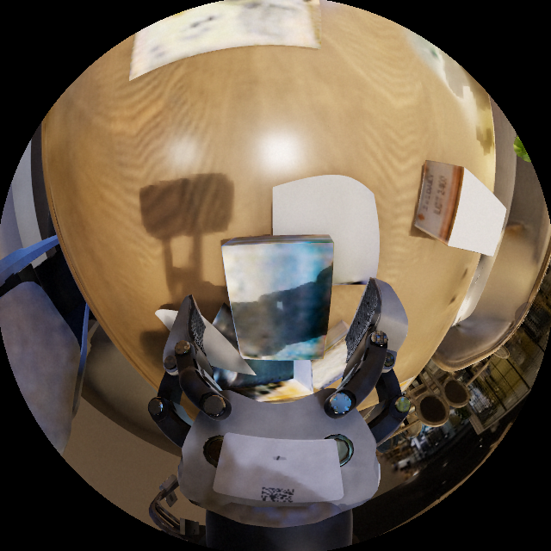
How far does the spot at x=268, y=474 sit from the white box at x=449, y=213?
A) 0.213 m
B) 0.367 m
Answer: A
Let me know the depth of the white box at x=449, y=213.
A) 0.116 m
B) 0.056 m
Answer: A
Please report the distance between the lens and the spot at x=268, y=474.
A) 0.026 m
B) 0.038 m
Answer: B
